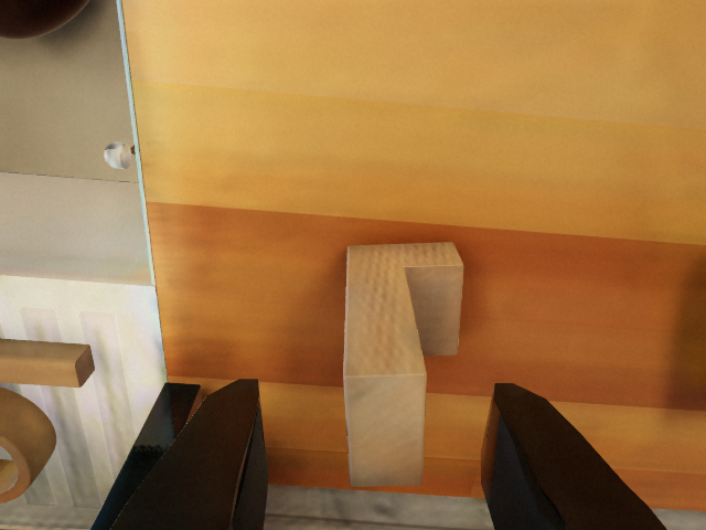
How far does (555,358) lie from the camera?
149 mm

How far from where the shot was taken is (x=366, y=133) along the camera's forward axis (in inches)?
4.64

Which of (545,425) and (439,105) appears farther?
(439,105)

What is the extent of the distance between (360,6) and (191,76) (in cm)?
4.3

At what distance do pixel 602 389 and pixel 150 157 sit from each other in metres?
0.155

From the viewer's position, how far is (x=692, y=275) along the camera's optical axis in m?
0.136

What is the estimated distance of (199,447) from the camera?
79mm

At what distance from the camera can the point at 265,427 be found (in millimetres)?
163

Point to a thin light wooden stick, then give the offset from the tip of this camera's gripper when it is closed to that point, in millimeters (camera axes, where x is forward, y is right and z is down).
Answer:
(62,362), offset (36, -91, -6)

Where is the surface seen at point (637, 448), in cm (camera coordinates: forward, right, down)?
(16.7, 10.1, 6.6)

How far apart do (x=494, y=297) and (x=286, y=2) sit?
9.6cm

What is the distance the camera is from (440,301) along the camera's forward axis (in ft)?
0.400

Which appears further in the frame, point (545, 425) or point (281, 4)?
point (281, 4)

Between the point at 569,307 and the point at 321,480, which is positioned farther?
the point at 321,480

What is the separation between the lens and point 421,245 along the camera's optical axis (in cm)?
12.8

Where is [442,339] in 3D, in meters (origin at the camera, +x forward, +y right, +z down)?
(0.127, 0.024, 0.020)

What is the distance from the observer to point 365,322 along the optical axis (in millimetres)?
96

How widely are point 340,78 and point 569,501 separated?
0.097m
